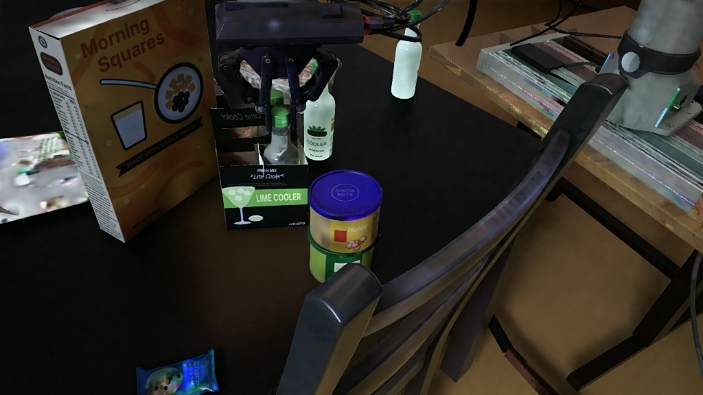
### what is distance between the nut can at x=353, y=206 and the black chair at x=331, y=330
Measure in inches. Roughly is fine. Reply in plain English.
Straight-line distance, the nut can at x=353, y=206 to the black chair at x=331, y=330: 12 inches.

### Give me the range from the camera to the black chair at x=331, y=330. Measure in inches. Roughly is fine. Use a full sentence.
From the viewpoint of this photo, the black chair at x=331, y=330 is 12 inches away.

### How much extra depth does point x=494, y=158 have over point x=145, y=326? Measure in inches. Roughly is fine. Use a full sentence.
The camera's distance to point x=494, y=158 is greater than its distance to point x=145, y=326 by 12 inches.

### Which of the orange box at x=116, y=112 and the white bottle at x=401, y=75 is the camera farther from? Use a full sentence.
Of the orange box at x=116, y=112 and the white bottle at x=401, y=75, the more remote from the camera is the white bottle.

